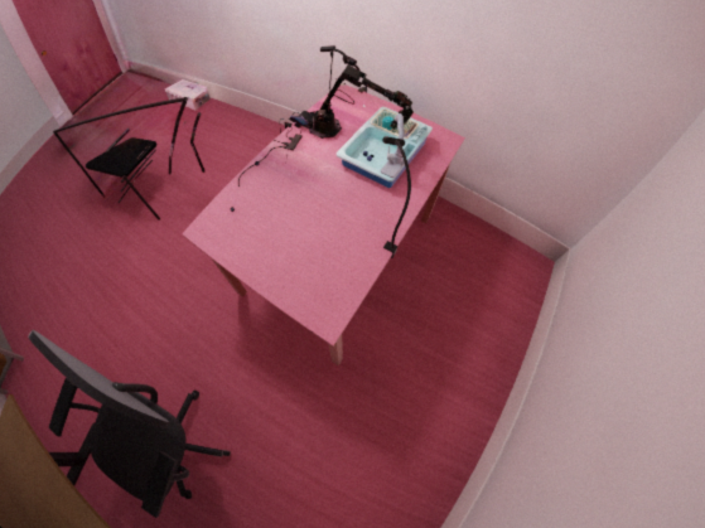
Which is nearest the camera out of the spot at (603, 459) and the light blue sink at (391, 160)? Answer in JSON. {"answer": "spot at (603, 459)"}
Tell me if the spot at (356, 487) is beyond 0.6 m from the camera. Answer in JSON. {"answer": true}
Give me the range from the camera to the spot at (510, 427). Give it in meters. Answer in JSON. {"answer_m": 1.44}
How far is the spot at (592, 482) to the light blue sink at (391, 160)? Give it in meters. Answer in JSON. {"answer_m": 1.41}
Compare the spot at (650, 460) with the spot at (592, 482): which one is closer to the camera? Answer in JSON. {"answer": "spot at (650, 460)"}
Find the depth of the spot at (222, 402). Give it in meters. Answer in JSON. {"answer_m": 1.65}
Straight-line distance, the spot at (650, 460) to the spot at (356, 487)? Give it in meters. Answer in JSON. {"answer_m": 1.39}
